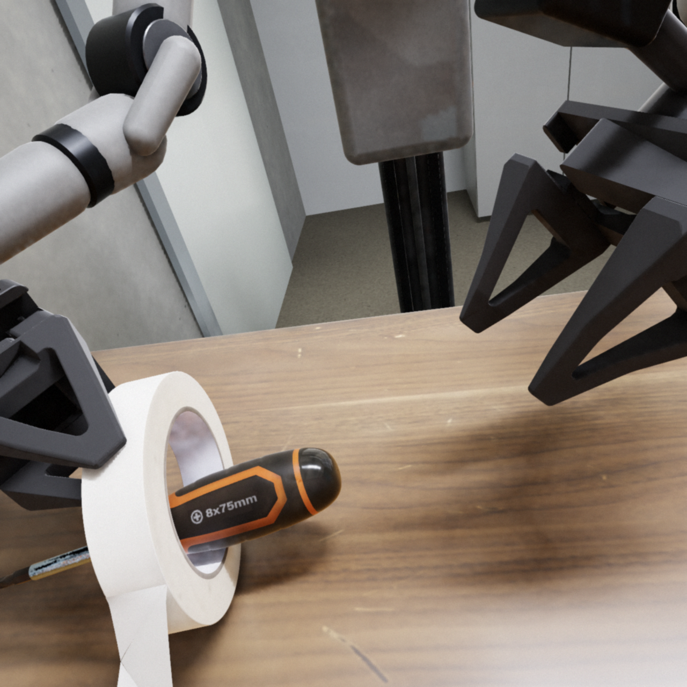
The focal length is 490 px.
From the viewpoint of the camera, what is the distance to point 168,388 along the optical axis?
227 millimetres

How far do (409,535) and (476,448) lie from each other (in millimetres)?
70

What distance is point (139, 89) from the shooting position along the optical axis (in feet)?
1.355

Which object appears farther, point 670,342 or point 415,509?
point 415,509

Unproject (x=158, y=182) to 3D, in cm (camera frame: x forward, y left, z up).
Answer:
(125.2, 47.0, 40.8)

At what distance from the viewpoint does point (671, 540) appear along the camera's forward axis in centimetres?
23.5

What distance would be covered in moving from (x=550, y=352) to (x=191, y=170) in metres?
1.485

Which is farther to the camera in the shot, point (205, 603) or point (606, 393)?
point (606, 393)

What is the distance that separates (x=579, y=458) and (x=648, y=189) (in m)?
0.171

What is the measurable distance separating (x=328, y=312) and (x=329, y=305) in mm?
52

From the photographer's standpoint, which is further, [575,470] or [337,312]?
[337,312]

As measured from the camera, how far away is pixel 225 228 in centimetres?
168.2

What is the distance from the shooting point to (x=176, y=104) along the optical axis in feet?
1.387

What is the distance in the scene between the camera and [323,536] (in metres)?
0.273

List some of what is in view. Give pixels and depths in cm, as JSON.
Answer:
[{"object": "white masking tape", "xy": [177, 591], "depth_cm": 19.0}]

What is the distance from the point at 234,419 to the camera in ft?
1.201

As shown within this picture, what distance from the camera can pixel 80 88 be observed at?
1050 mm

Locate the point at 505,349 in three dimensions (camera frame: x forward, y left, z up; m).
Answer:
(0.371, -0.122, -0.004)
